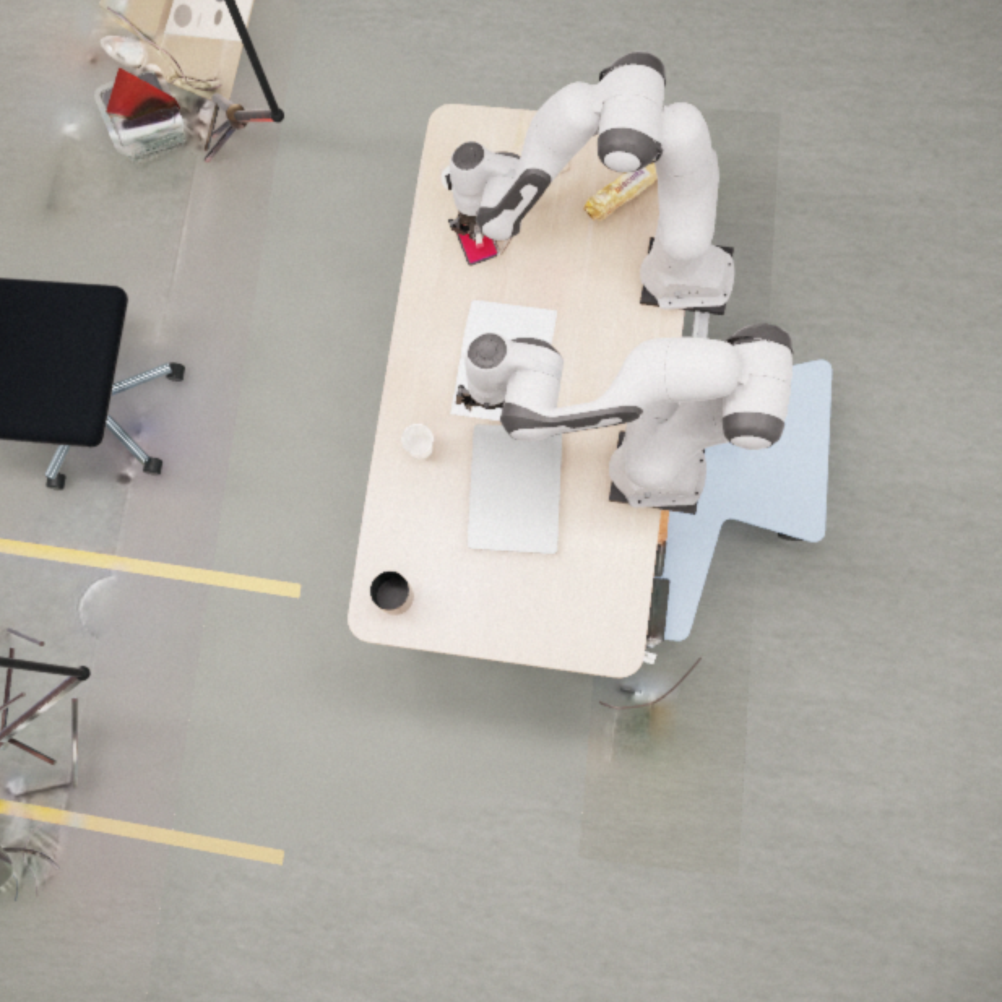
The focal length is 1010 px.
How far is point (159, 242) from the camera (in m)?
3.387
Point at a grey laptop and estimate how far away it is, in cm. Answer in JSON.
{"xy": [509, 494], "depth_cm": 239.1}
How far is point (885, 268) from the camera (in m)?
3.166
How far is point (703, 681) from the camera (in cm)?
296.9
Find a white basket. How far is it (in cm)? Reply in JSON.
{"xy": [125, 104], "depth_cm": 332.6}
